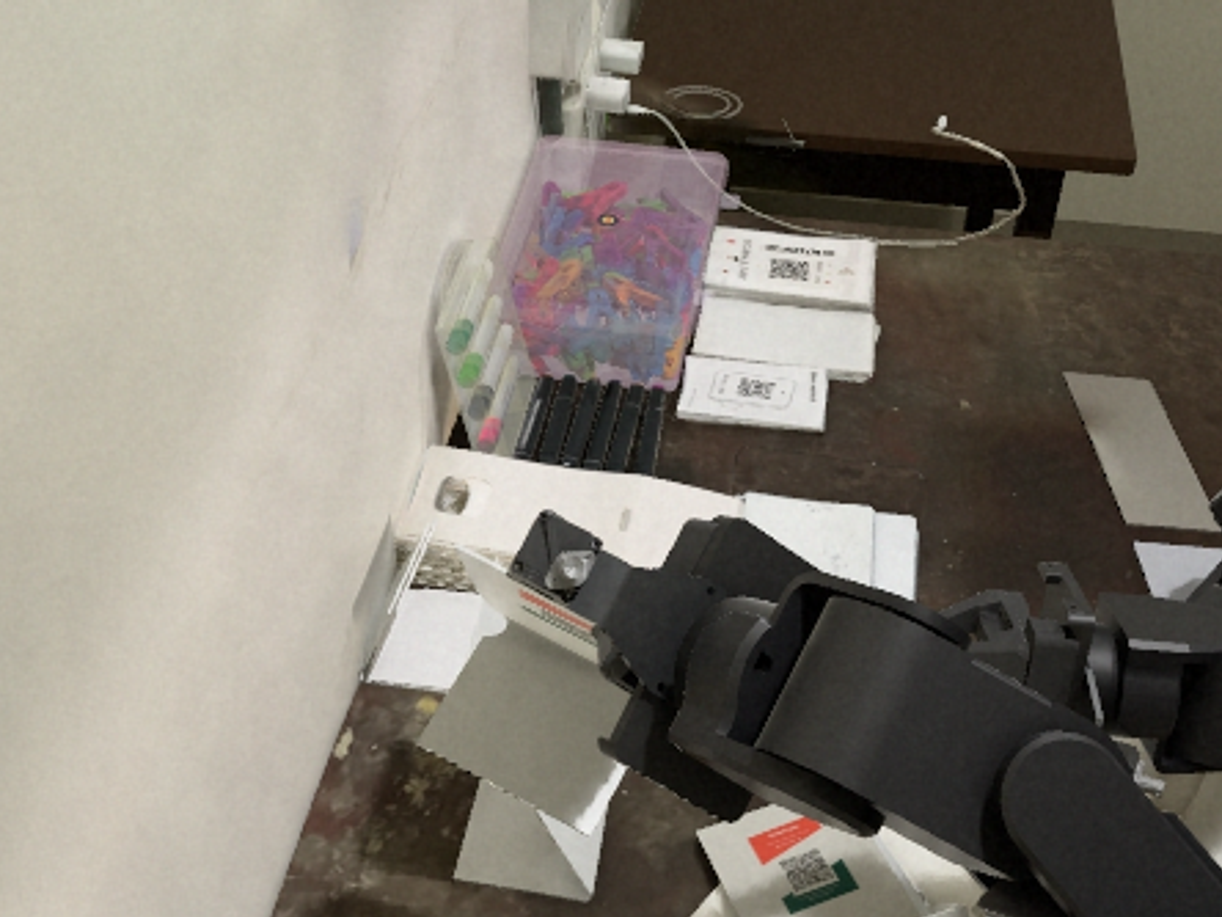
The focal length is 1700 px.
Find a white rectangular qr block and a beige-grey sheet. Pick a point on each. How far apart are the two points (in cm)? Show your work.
White rectangular qr block: at (780, 392), depth ≈ 147.2 cm
Beige-grey sheet: at (1149, 472), depth ≈ 139.2 cm
Offset in the image plane ≈ 29.7 cm
Depth offset = 147.2 - 139.2 = 8.0 cm
Straight-line distance = sqrt(offset in the image plane^2 + depth offset^2) = sqrt(29.7^2 + 8.0^2) = 30.8 cm
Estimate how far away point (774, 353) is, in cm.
151.0
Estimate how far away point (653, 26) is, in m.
2.025
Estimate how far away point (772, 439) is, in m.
1.438
